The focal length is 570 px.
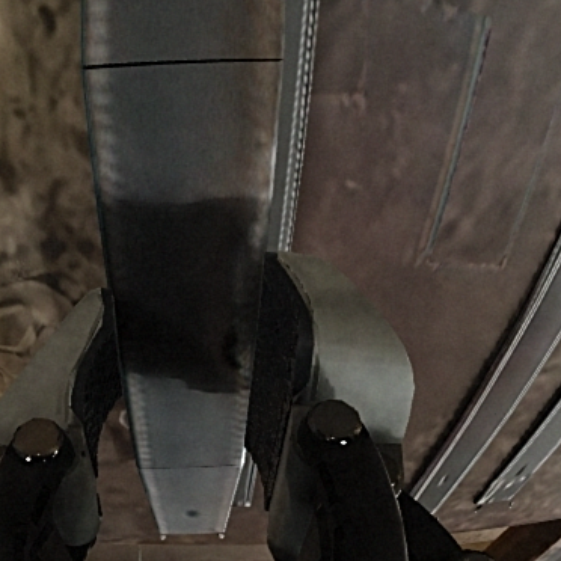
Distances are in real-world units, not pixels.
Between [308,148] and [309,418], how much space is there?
0.132m

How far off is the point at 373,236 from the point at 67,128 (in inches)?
4.77

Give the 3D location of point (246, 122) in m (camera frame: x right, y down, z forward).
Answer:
(-0.006, -0.028, 0.099)

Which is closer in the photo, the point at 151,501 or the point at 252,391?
the point at 252,391

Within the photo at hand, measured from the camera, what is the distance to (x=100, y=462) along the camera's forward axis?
309mm

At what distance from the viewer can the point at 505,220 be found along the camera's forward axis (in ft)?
0.733

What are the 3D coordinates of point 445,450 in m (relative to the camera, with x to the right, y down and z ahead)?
(0.103, 0.103, 0.331)

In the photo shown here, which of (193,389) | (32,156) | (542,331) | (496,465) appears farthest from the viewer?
(496,465)

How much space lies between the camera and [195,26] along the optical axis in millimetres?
88

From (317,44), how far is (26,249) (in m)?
0.133

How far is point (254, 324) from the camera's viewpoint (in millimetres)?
134

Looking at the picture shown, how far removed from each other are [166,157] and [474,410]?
0.856 feet

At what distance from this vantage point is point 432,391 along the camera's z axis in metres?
0.297

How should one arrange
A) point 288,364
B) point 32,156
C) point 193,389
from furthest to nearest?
point 32,156 > point 193,389 > point 288,364

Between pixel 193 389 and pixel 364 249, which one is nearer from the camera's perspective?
pixel 193 389

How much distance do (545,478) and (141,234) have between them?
1.333 feet

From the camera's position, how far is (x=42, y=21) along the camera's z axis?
152mm

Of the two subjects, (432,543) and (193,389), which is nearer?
(432,543)

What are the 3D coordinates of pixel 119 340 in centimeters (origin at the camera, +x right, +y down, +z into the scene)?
(-3.8, 1.4, 13.2)

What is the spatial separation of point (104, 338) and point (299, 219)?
0.396ft

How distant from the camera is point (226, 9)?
0.286 feet

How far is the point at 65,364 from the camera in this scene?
0.326ft

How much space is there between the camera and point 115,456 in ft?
1.005
